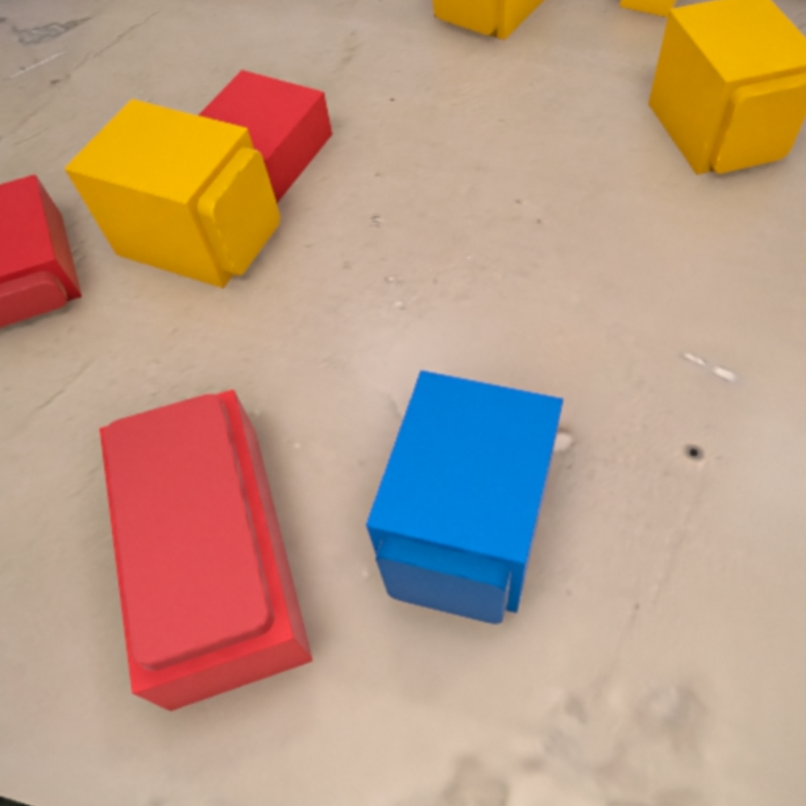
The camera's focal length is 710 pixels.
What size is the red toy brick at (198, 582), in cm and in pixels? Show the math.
Actual size ≈ 6.5 cm
Opposite edges: (155, 408), (226, 692)
Apparent size = √((226 - 155)² + (692 - 408)²) = 293 px
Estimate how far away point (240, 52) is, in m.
0.268
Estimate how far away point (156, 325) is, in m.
0.205
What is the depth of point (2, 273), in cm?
19.4
